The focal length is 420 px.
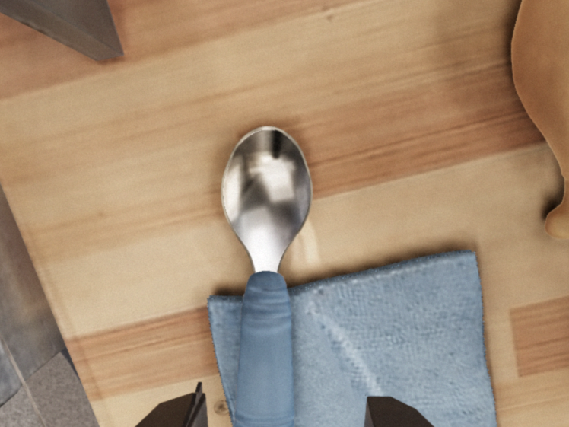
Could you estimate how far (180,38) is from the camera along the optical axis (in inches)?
5.82

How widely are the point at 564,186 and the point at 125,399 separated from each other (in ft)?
0.627

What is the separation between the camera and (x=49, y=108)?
152 mm

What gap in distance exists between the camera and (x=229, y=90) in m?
0.150

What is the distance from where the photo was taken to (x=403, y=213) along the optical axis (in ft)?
0.511

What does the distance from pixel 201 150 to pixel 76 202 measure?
52mm

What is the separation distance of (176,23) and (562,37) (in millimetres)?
117

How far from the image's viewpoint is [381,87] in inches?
5.87

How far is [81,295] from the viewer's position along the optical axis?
0.163m

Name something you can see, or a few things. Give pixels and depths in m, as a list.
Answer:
- spoon (280, 173): 0.152 m

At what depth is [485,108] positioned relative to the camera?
150 millimetres

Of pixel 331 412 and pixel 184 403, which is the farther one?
pixel 331 412

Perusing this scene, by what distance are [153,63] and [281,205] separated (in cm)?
6.6

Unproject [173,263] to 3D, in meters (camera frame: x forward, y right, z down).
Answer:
(0.160, -0.043, 0.020)

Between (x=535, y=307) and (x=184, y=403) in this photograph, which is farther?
(x=535, y=307)

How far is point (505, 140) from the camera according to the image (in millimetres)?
151

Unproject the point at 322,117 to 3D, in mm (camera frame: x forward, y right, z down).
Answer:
(151, 13, -34)
